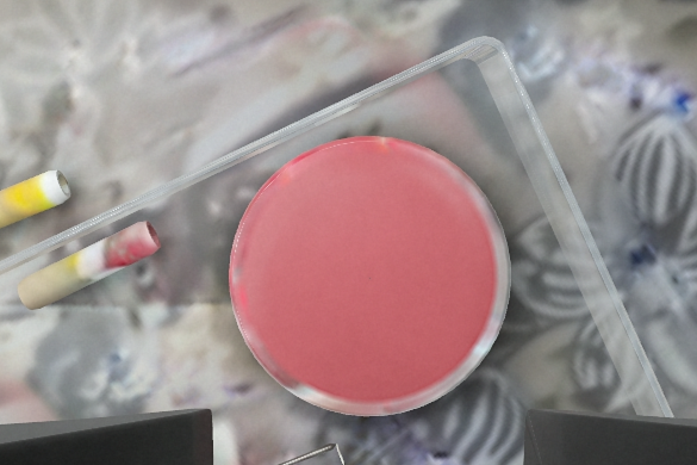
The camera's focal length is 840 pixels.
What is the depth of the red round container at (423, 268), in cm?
14.0
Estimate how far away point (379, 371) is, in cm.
14.2
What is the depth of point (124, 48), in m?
0.147
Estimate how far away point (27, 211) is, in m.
0.143
